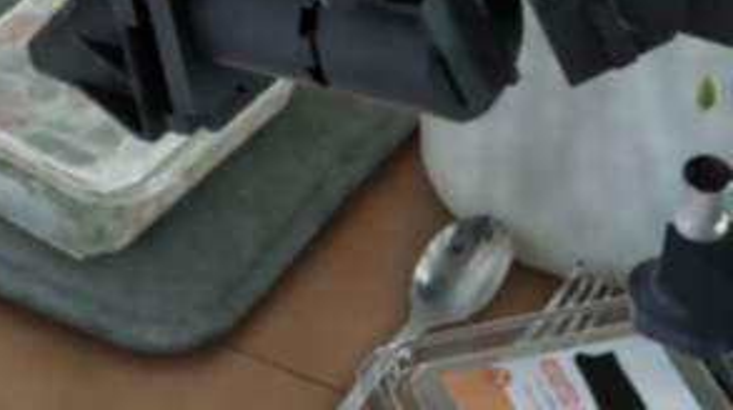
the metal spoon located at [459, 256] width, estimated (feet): 0.1
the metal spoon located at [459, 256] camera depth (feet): 5.0
